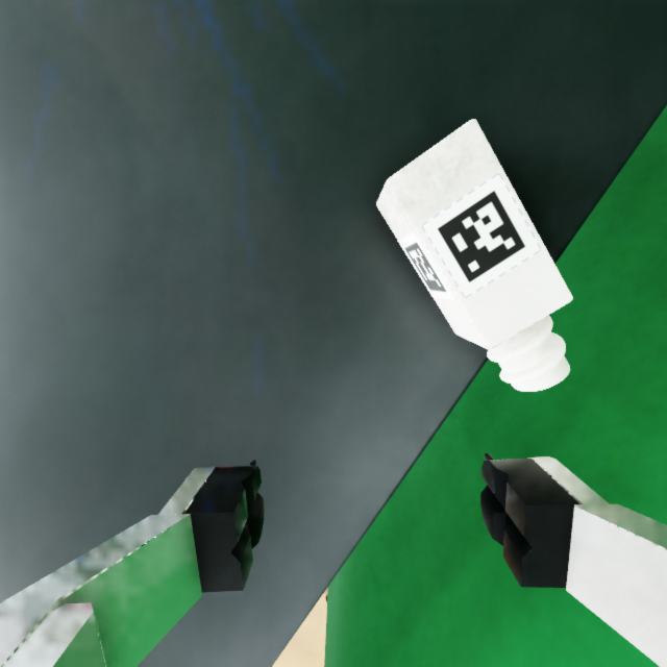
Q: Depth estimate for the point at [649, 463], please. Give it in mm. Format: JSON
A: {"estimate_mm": 295}
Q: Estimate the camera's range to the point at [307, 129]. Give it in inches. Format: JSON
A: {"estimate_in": 4.6}
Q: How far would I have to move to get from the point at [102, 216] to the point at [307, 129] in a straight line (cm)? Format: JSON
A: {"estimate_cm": 8.9}
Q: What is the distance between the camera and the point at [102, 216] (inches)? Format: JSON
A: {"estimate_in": 4.9}
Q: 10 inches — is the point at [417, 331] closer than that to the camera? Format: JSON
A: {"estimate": true}
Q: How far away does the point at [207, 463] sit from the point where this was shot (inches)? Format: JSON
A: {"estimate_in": 5.6}
